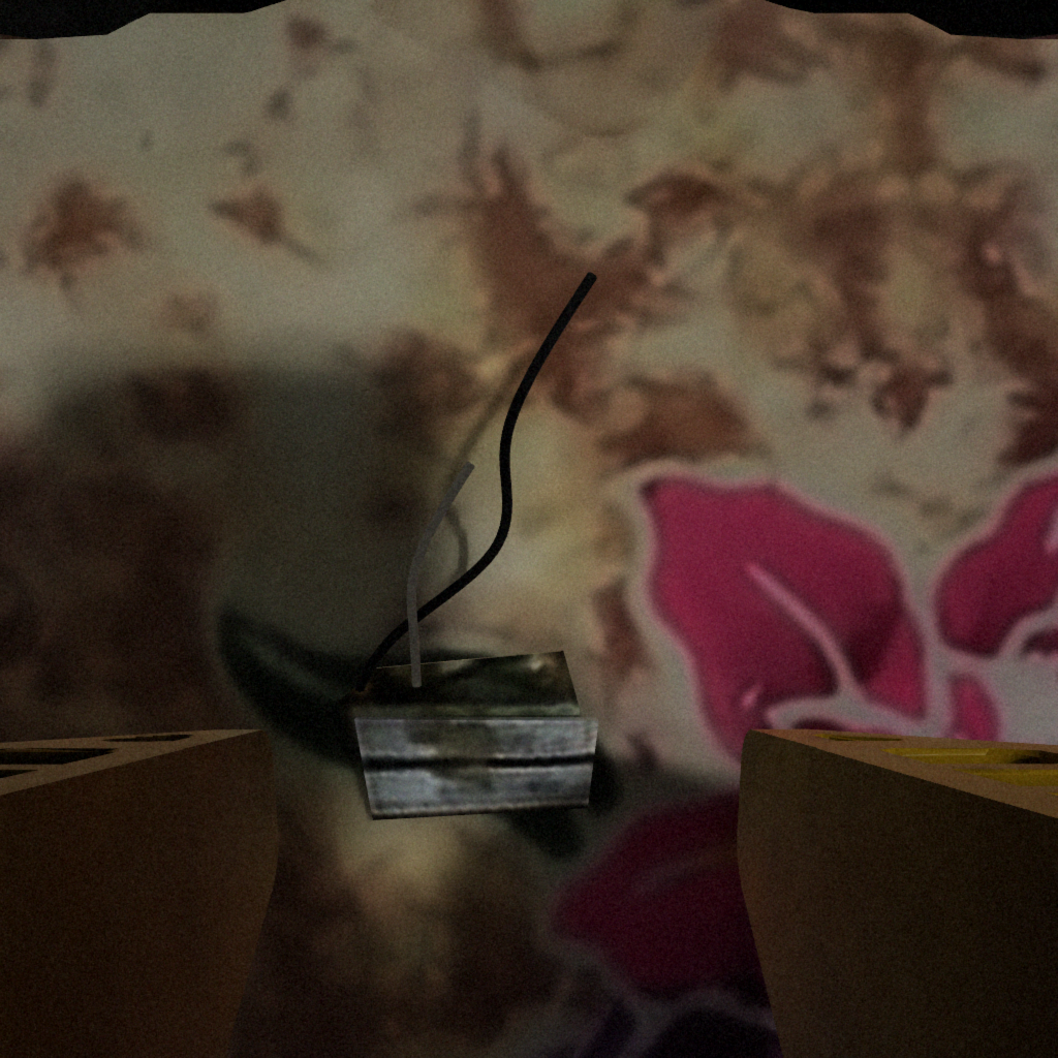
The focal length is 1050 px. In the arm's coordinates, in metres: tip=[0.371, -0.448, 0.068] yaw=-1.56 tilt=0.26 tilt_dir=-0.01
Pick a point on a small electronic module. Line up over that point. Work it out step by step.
Small electronic module: pixel (405, 738)
Going straight down, the gripper lands at: (510, 747)
Offset right in the image ~ -0.012 m
Offset up in the image ~ 0.001 m
Image right, in the arm's axes = (cos(yaw), sin(yaw)) = (cos(-1.56), sin(-1.56)) = (0.011, -1.000)
Image up, in the arm's axes = (-sin(yaw), cos(yaw)) = (1.000, 0.011)
Move = offset right * image right + offset up * image up = -0.012 * (0.011, -1.000) + 0.001 * (1.000, 0.011) = (0.001, 0.012) m
Target = tip + move = (0.371, -0.448) + (0.001, 0.012) = (0.372, -0.436) m
Length of the move = sqrt(0.001**2 + 0.012**2) = 0.012 m
Lined up already (within 0.02 m)? 0.012 < 0.02, so yes
